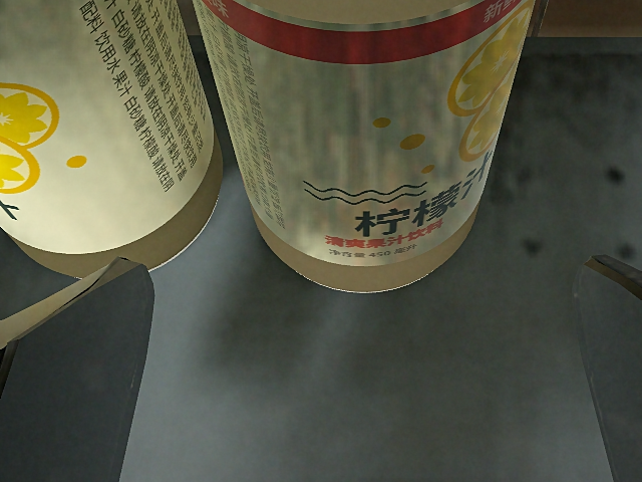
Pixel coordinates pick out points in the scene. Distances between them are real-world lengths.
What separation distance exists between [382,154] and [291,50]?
1.21 inches

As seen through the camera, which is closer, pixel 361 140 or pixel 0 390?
pixel 0 390

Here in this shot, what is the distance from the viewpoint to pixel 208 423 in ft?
0.639

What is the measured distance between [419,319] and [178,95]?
0.087m

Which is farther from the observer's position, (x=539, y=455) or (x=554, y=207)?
(x=554, y=207)

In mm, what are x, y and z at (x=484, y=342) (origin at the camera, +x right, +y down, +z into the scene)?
(43, 27, 200)

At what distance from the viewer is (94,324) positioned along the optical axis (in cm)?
11.9

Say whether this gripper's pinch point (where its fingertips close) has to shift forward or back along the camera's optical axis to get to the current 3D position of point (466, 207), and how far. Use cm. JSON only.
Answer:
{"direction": "forward", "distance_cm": 3.9}

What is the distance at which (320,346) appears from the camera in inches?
7.96

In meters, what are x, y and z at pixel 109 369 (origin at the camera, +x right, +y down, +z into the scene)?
(-0.035, 0.021, 0.127)

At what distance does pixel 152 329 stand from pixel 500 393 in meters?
0.094

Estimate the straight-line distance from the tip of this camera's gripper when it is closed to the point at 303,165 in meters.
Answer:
0.021

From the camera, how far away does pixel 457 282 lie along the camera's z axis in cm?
20.8

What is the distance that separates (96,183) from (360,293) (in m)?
0.079

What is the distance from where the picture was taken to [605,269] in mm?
130

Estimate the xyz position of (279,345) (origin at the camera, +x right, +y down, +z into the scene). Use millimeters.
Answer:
(-11, 28, 203)

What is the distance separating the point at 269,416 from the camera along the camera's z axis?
0.195 metres

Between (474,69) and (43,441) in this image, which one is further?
(474,69)

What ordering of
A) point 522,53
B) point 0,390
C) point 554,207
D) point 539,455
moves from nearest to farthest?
point 0,390
point 539,455
point 554,207
point 522,53

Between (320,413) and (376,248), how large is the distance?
0.048 m

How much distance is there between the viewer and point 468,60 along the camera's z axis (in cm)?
12.4

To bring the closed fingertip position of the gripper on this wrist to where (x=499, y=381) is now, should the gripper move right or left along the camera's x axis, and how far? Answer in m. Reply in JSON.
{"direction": "right", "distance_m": 0.040}

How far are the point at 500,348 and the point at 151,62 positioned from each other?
0.373 ft

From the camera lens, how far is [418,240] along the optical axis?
0.177 m

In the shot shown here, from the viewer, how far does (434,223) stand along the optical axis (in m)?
0.173

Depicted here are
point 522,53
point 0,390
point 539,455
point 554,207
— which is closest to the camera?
point 0,390

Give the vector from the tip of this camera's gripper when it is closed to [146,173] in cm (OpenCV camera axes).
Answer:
(-4.6, -1.8, 3.2)
